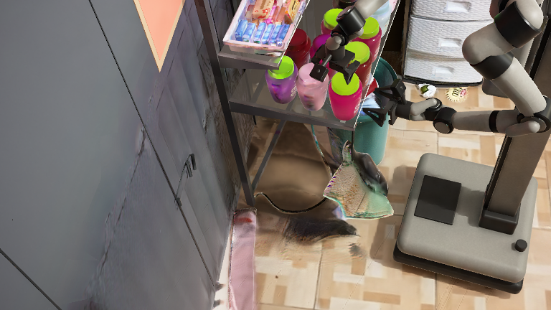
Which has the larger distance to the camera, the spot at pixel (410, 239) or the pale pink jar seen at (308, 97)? The spot at pixel (410, 239) is deeper.
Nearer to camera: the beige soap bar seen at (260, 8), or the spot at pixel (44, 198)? The spot at pixel (44, 198), by the look of it.
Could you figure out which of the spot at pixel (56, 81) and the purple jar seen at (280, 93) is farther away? That would be the purple jar seen at (280, 93).
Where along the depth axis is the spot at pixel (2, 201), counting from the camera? It's about 0.98 meters away.
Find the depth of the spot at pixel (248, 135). The spot at pixel (248, 135) sits about 2.83 meters away.
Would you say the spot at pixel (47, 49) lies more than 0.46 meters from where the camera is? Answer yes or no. yes
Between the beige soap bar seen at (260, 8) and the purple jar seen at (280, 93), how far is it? Straight line: 0.28 meters.
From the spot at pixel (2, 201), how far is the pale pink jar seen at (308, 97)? I'd say 1.14 meters.
